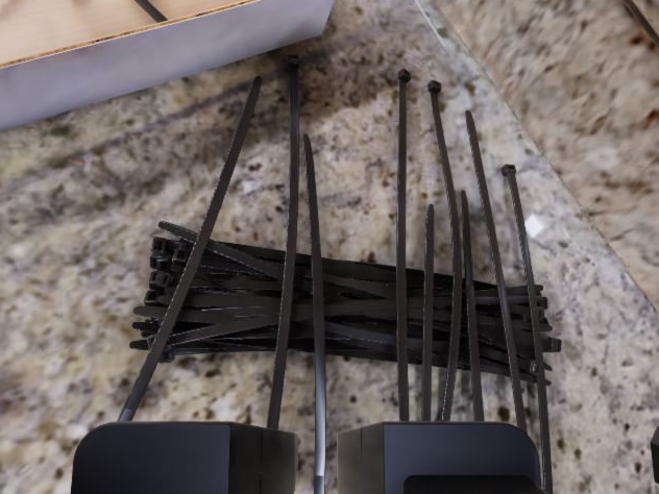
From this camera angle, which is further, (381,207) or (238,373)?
(381,207)

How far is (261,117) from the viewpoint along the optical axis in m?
0.20

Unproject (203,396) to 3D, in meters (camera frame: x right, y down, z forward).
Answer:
(-0.054, 0.064, 0.164)

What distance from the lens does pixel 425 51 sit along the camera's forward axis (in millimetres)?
243

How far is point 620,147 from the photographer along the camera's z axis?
0.693ft

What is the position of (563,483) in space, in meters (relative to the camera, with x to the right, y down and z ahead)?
(0.123, 0.124, 0.201)

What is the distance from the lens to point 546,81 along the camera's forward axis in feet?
0.73

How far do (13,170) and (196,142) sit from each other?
0.08 meters

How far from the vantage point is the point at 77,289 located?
16.0cm

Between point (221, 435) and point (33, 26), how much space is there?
21.0 cm

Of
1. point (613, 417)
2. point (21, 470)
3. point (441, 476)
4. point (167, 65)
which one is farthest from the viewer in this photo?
point (613, 417)

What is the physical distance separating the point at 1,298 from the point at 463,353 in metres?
0.21

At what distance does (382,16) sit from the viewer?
0.24 metres

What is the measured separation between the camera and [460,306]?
189 millimetres

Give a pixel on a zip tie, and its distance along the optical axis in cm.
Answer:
(322,452), 16.3 cm

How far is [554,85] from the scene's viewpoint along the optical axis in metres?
0.22

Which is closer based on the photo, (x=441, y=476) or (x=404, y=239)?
(x=441, y=476)
